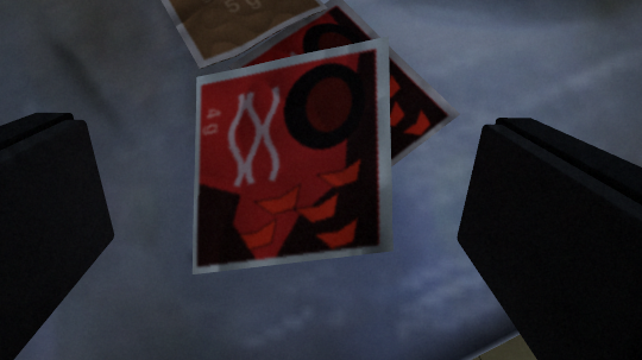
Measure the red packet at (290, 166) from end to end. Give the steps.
Physical span ≈ 6.2 cm
Endpoints: (288, 57), (293, 262)
Span in the image = √((293 - 288)² + (262 - 57)²) = 205 px
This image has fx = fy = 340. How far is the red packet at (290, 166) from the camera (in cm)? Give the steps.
Distance from the camera = focal length · physical span / span in the image = 340 · 6.2 / 205 = 10.3 cm
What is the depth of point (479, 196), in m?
0.064
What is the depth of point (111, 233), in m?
0.071
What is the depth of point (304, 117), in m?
0.101
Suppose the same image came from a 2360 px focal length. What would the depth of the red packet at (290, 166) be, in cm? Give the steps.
Distance from the camera = focal length · physical span / span in the image = 2360 · 6.2 / 205 = 71.4 cm
